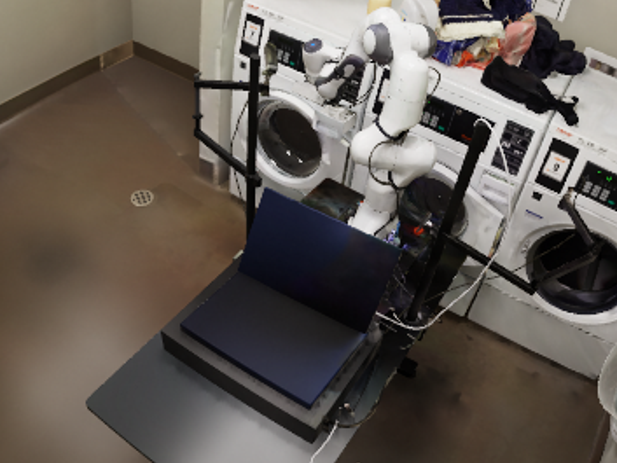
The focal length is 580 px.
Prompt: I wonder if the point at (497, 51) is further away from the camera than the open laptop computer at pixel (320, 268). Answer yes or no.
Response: Yes

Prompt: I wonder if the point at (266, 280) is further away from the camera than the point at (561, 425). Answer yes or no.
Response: No

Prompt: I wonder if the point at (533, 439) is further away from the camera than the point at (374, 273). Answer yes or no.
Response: Yes

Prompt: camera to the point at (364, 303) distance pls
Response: 147 cm

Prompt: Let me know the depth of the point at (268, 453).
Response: 136 cm

